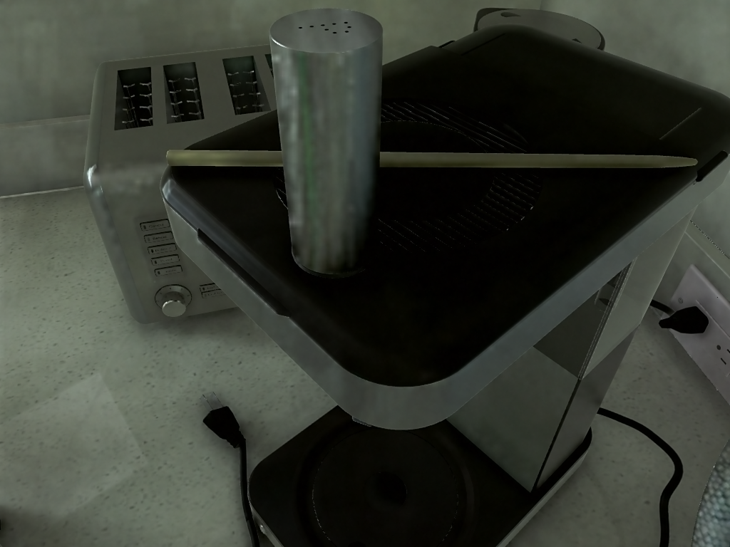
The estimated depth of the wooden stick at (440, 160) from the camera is 25.7 cm.
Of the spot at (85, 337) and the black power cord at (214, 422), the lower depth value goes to the black power cord at (214, 422).
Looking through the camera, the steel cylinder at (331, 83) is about 16.0 cm away.
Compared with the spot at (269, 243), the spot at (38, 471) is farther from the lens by 29.8 cm.
